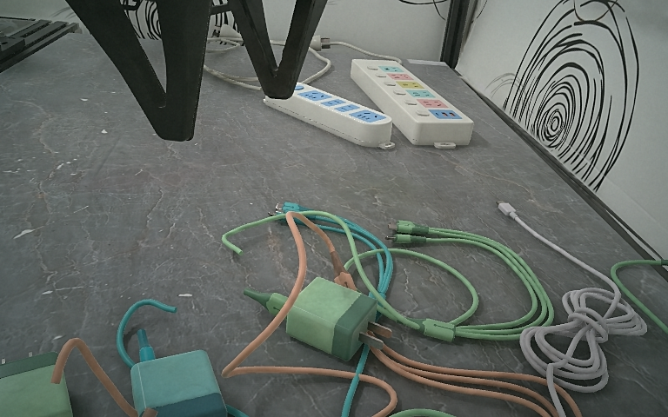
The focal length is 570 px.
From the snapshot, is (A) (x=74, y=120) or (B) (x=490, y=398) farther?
(A) (x=74, y=120)

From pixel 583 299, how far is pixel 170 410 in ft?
0.938

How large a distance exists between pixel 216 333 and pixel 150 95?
180 mm

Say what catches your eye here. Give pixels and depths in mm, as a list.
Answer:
- green plug (325,322): 338 mm
- white power strip (419,126): 671 mm
- white coiled cable (618,303): 394 mm
- orange-tan cable (345,279): 379 mm

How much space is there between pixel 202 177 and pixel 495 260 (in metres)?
0.285

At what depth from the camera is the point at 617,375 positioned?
35.9cm

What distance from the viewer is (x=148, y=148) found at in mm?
603

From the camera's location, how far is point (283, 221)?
48.6 cm

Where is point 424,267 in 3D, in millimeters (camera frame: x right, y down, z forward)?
(72, 47, 449)

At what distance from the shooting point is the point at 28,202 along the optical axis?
0.477 metres

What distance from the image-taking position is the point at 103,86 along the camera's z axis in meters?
0.772

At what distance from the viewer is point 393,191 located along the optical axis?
0.566 metres

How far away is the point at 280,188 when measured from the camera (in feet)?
1.801

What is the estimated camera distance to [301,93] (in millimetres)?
731

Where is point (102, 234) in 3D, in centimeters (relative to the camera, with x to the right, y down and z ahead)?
(-18.3, 2.0, 44.6)

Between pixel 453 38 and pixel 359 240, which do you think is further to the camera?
pixel 453 38

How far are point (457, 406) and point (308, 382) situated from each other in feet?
0.284

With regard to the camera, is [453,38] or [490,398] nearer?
[490,398]
